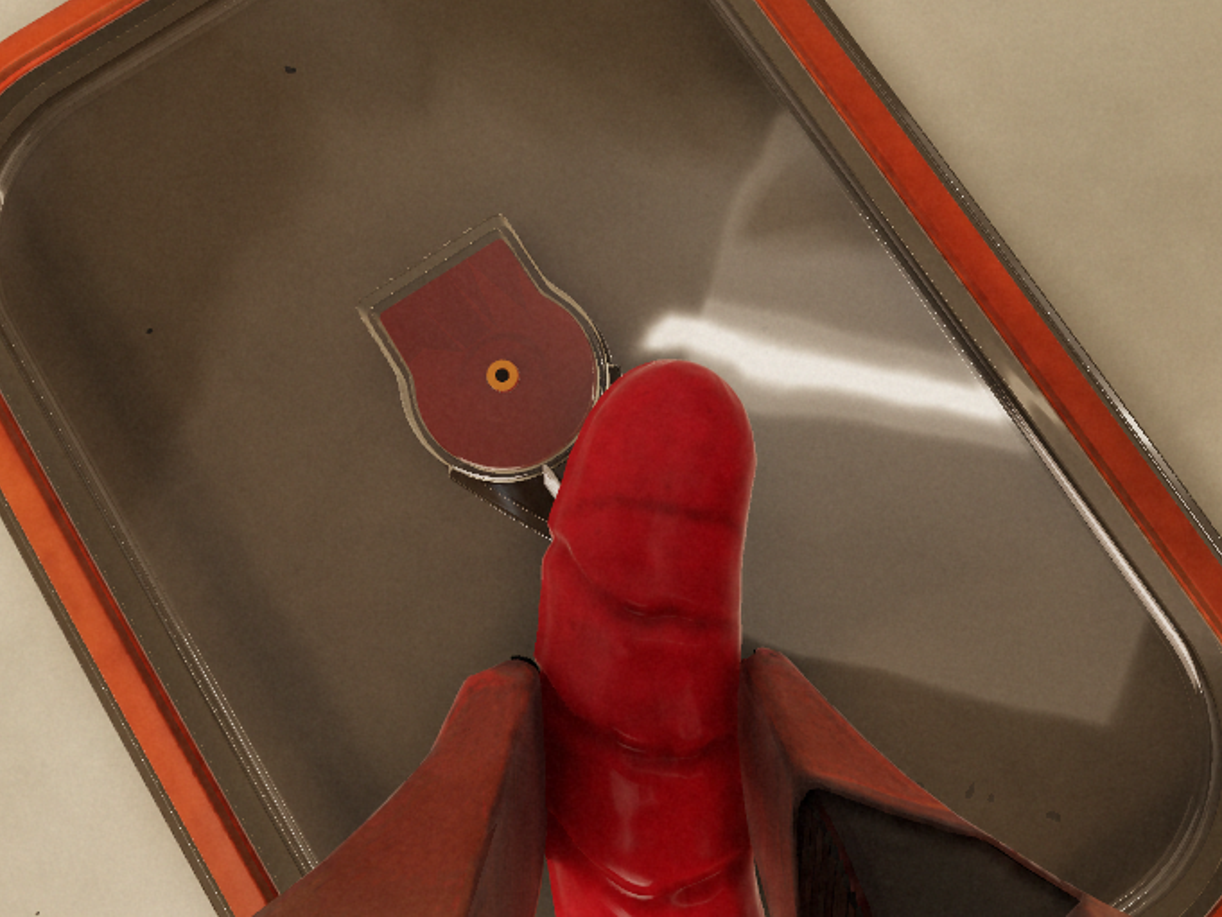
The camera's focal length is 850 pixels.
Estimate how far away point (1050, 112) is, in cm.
14.6
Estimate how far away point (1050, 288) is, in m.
0.14
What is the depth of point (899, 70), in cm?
14.8
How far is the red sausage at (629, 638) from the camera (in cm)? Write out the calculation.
Real span ≈ 2.7 cm
Endpoints: (536, 640), (740, 637)
Span in the image = √((740 − 536)² + (640 − 637)²) = 204 px
Distance = focal length × real span / span in the image = 850 × 2.7 / 204 = 11.2 cm
